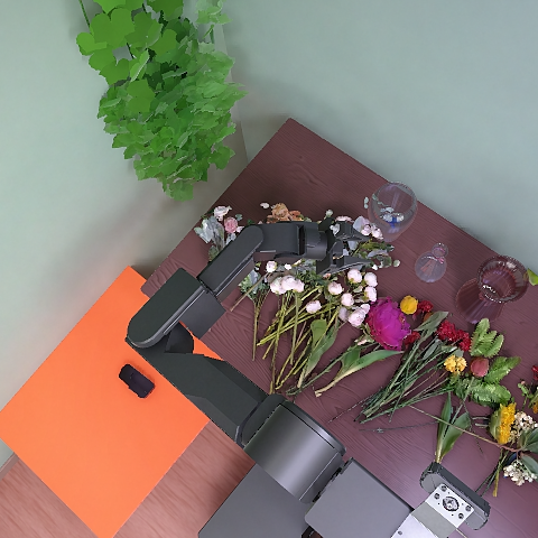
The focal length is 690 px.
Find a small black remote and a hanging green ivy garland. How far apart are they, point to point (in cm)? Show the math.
Small black remote: pixel (142, 385), depth ≈ 201.7 cm
Hanging green ivy garland: pixel (116, 29), depth ≈ 114.0 cm
Offset across the image ≈ 73.5 cm
Depth offset = 201.7 − 114.0 = 87.7 cm
Straight-line distance = √(offset across the image² + depth offset²) = √(73.5² + 87.7²) = 114.4 cm
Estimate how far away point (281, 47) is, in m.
1.560
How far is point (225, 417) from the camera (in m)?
1.097
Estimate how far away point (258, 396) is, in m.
1.097
